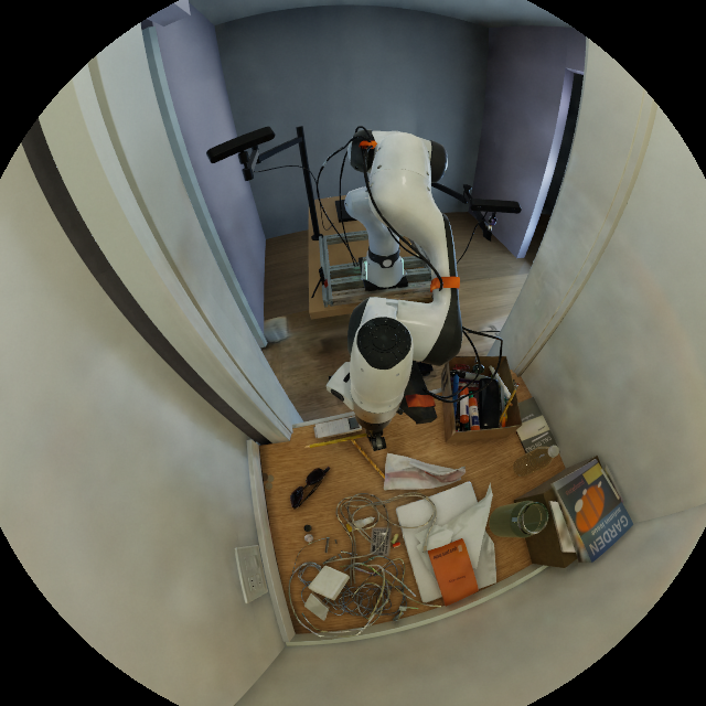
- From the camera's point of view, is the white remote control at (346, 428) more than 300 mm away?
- Yep.
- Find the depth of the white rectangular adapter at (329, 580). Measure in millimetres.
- Around 482 mm.
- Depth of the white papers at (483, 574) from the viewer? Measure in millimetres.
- Around 471 mm.
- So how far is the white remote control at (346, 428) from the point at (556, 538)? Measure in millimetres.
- Around 633 mm.
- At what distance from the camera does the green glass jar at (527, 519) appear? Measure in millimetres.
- Around 496 mm.
